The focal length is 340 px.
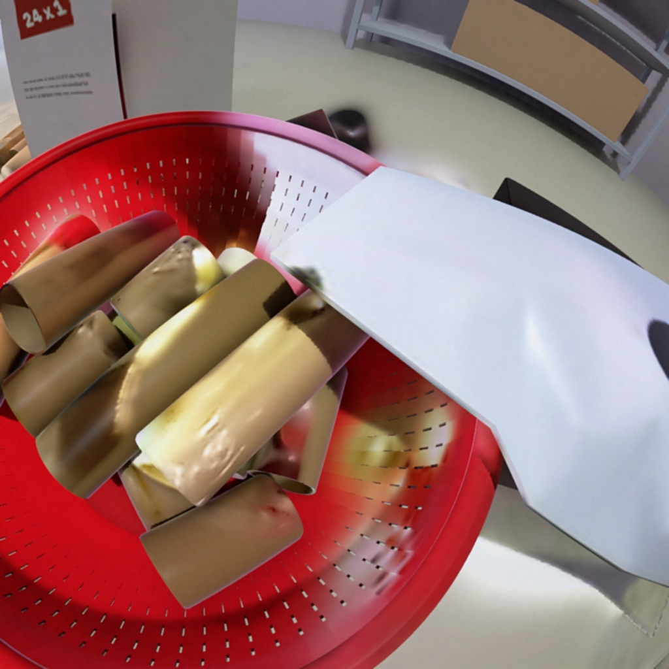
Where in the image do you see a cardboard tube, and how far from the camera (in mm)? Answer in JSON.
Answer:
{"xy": [198, 570], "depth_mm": 147}

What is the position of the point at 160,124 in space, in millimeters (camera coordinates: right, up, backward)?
(-167, 201, -257)

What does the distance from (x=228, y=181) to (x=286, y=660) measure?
38.7 centimetres

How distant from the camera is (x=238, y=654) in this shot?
117mm

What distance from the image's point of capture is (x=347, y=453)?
0.868 ft

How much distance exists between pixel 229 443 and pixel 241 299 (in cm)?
10.1

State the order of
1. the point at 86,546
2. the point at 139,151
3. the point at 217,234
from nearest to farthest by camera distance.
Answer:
the point at 86,546
the point at 139,151
the point at 217,234

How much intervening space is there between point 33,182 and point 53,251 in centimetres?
8.8

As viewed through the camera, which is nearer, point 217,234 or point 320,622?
point 320,622

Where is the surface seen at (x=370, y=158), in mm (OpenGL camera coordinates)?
(30, 149, -263)

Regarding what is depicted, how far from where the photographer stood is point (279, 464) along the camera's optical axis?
221 millimetres

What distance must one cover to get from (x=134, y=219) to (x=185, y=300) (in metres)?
0.116

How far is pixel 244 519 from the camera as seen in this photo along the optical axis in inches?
6.95

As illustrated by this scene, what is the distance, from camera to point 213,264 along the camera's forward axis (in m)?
0.251

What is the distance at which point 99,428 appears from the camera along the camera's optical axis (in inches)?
6.61

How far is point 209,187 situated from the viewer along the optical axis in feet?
1.064

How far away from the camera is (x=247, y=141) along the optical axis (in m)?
0.290

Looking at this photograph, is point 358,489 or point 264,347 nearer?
point 264,347
